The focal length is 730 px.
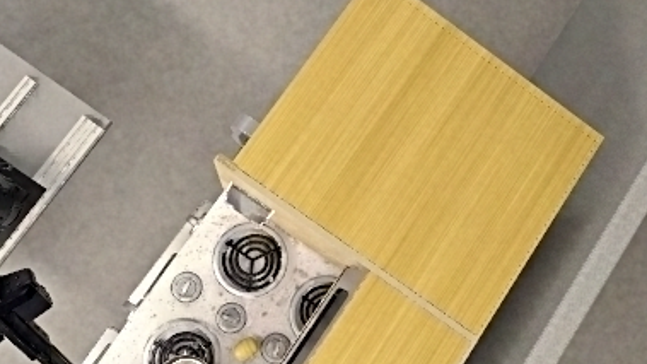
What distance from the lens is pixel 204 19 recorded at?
1.962 m

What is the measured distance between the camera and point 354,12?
91.9cm

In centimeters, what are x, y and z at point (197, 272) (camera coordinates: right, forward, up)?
(-22.2, 131.4, -15.9)

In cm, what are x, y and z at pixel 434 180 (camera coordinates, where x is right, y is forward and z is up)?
(14.0, 91.2, 0.2)

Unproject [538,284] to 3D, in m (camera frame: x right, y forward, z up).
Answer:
(0.316, 1.057, -0.150)

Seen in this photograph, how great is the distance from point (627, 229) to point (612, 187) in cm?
8.9

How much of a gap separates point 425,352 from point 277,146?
0.311 meters

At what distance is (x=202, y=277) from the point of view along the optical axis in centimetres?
131.4

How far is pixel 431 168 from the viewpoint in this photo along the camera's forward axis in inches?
35.95

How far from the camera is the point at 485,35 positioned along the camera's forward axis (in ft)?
6.709

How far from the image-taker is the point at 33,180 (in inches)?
47.21

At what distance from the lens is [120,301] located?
1883 millimetres

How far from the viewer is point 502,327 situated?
1079 mm

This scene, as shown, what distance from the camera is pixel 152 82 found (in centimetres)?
193.4

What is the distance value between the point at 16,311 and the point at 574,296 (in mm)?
694

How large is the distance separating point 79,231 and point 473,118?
1270mm

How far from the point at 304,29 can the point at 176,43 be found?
0.342m
